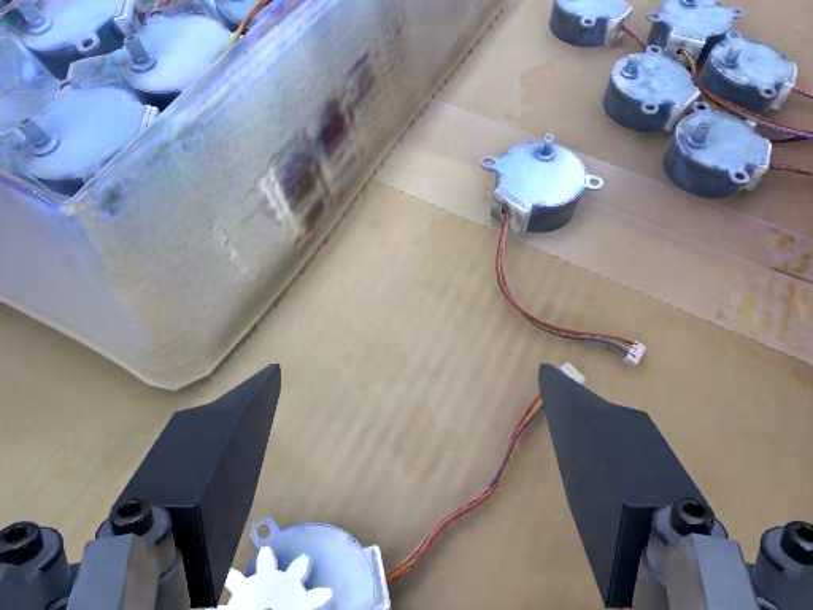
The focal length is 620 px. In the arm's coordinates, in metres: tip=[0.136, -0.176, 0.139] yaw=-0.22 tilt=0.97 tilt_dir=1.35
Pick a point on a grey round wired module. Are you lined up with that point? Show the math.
Grey round wired module: at (550, 193)
Where the gripper would land, going straight down: (408, 458)
Offset right in the picture ≈ 0.056 m
Offset up in the picture ≈ 0.103 m
Picture right, in the arm's axes = (cos(yaw), sin(yaw)) = (cos(-0.22), sin(-0.22)) = (0.976, -0.218)
Picture up, in the arm's axes = (-sin(yaw), cos(yaw)) = (0.218, 0.976)
Move = offset right × picture right + offset up × picture up = 0.056 × (0.976, -0.218) + 0.103 × (0.218, 0.976) = (0.077, 0.088) m
Goal = tip + move = (0.136, -0.176) + (0.077, 0.088) = (0.213, -0.088) m
Length of the move = √(0.077² + 0.088²) = 0.117 m
Lined up (within 0.02 m)? 0.117 ≥ 0.02, so no
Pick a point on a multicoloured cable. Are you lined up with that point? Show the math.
Multicoloured cable: at (537, 402)
Where the gripper would land, going straight down: (408, 458)
Offset right in the picture ≈ 0.044 m
Offset up in the picture ≈ 0.018 m
Picture right, in the arm's axes = (cos(yaw), sin(yaw)) = (cos(-0.22), sin(-0.22)) = (0.976, -0.218)
Picture up, in the arm's axes = (-sin(yaw), cos(yaw)) = (0.218, 0.976)
Move = offset right × picture right + offset up × picture up = 0.044 × (0.976, -0.218) + 0.018 × (0.218, 0.976) = (0.047, 0.008) m
Goal = tip + move = (0.136, -0.176) + (0.047, 0.008) = (0.183, -0.168) m
Length of the move = √(0.047² + 0.008²) = 0.048 m
Lined up (within 0.02 m)? 0.048 ≥ 0.02, so no
